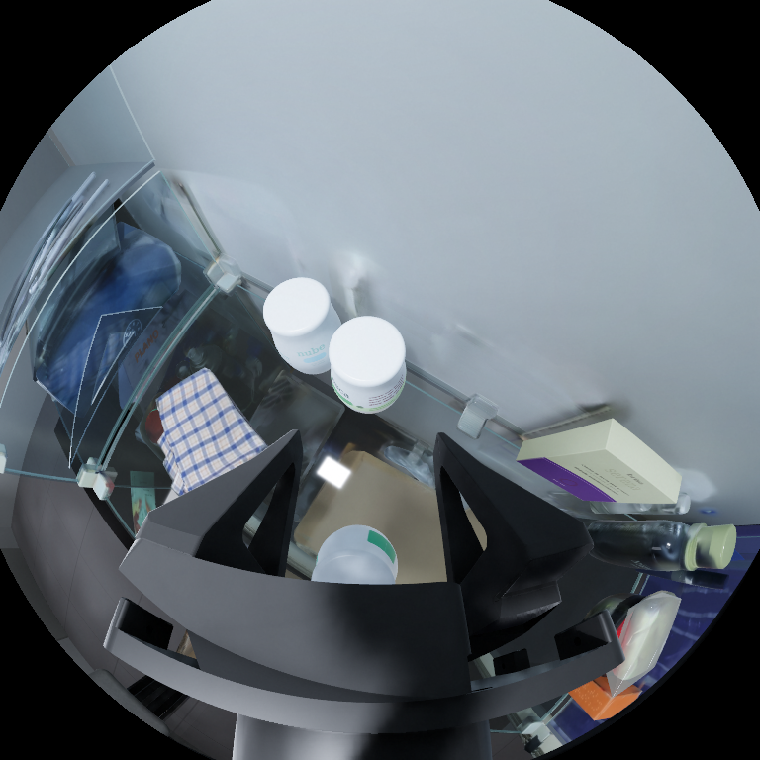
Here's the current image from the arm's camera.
- the white roll-on bottle at (367, 343) - width: 0.044 meters.
- the white roll-on bottle at (367, 343) size along longest axis: 0.065 meters.
- est. distance the white roll-on bottle at (367, 343) to the black bottle at (639, 543): 0.260 meters.
